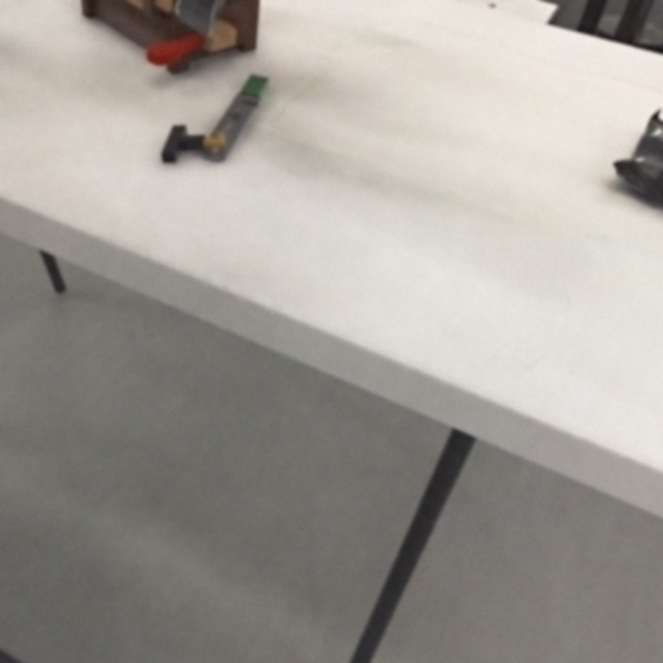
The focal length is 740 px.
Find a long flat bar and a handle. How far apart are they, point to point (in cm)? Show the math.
Long flat bar: pixel (253, 91), depth ≈ 66.9 cm
Handle: pixel (180, 134), depth ≈ 60.6 cm
Gap across the image ≈ 8.3 cm
Depth gap = 66.9 - 60.6 = 6.3 cm
Distance = sqrt(gap across the image^2 + depth gap^2) = sqrt(8.3^2 + 6.3^2) = 10.4 cm
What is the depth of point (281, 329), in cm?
49.5
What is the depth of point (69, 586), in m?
1.138
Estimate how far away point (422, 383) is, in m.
0.465
